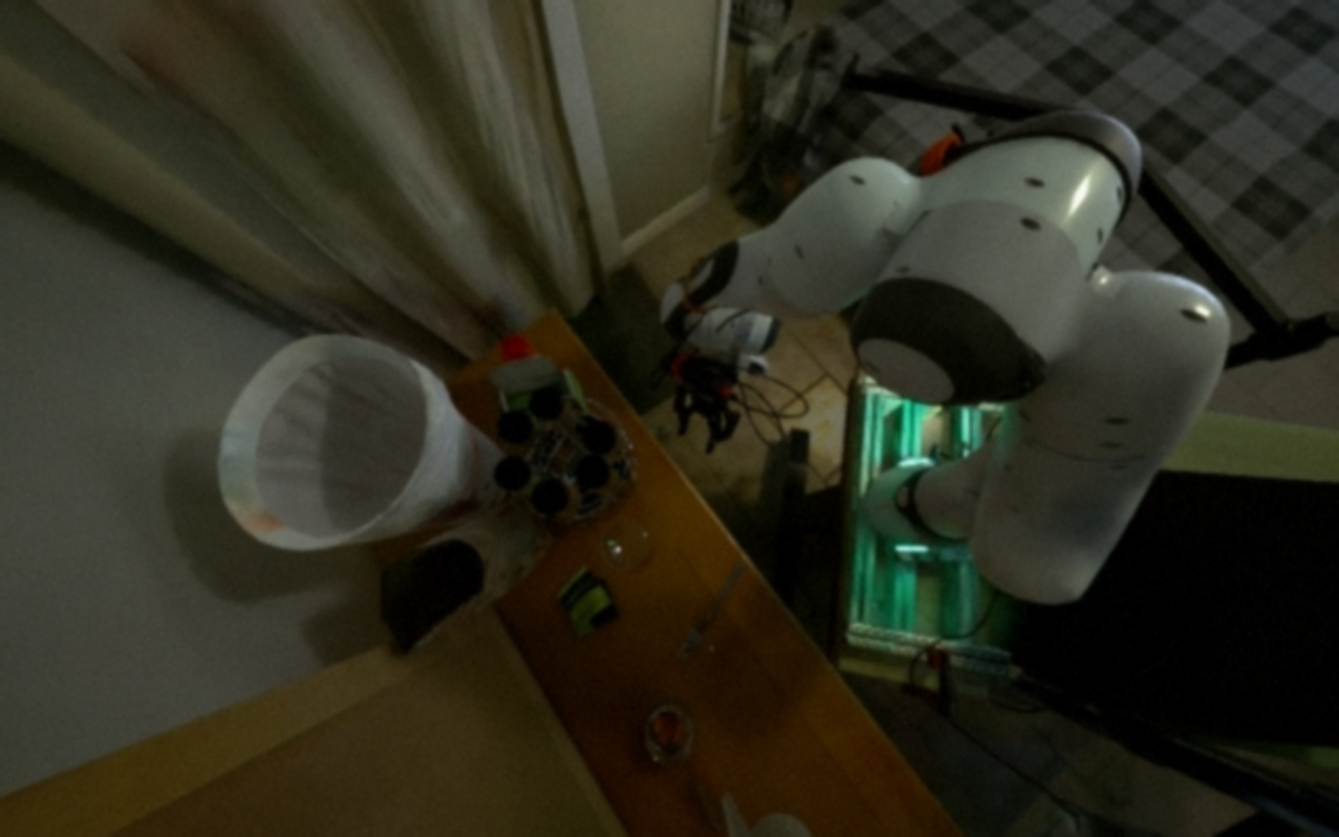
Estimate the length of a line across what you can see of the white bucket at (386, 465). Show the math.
Actual span ≈ 23.9 cm
Edge pixels: (341, 334), (372, 541)
Span in the image = sqrt((372 - 341)^2 + (541 - 334)^2) = 209 px
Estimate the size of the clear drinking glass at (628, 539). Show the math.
Actual span ≈ 8.4 cm
Edge pixels: (628, 514), (628, 572)
Span in the image = 572 - 514 = 58 px
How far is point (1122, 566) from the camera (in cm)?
64.6
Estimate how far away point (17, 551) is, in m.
0.380
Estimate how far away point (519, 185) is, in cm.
110.9
